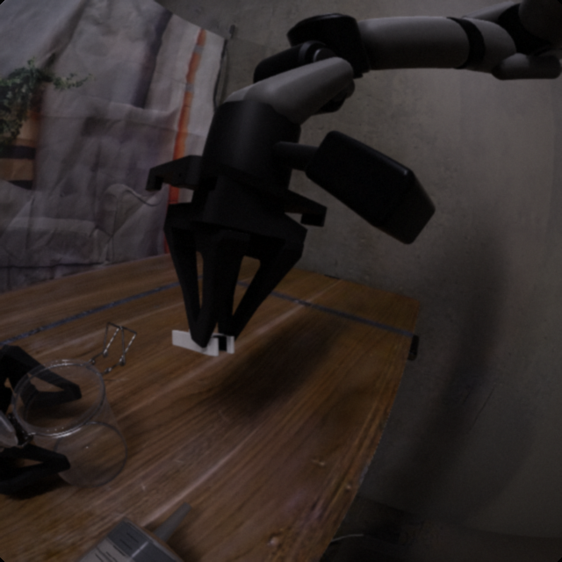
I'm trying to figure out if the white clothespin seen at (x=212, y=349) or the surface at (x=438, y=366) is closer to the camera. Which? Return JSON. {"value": "white clothespin seen at (x=212, y=349)"}
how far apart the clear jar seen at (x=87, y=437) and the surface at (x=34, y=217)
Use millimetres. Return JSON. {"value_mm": 607}
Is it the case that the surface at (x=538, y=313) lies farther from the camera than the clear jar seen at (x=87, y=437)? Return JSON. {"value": true}
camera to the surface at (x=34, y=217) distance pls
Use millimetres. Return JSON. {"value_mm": 444}
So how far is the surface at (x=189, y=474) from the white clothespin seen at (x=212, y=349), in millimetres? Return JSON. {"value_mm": 120}
